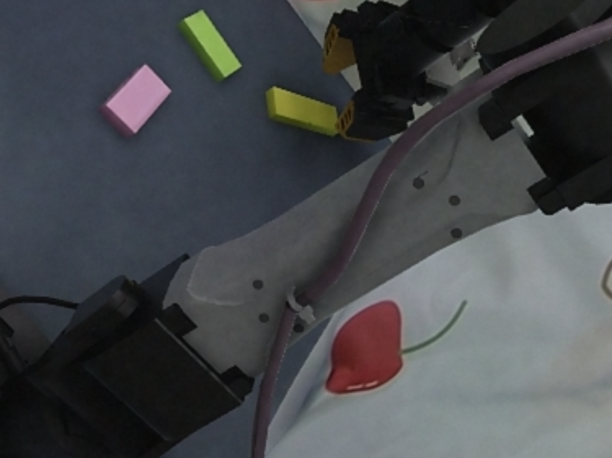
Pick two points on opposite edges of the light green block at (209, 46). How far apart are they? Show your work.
True span: about 6.3 cm
Edge pixels: (188, 16), (229, 74)
Span in the image = sqrt((229 - 188)^2 + (74 - 16)^2) = 71 px
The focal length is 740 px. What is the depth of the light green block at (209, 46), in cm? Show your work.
Depth = focal length * true span / span in the image = 740 * 6.3 / 71 = 65.7 cm
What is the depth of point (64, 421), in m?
0.396
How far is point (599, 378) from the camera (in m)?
0.531
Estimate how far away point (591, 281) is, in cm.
57.7
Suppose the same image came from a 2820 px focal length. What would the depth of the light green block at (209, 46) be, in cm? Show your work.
Depth = focal length * true span / span in the image = 2820 * 6.3 / 71 = 250.2 cm
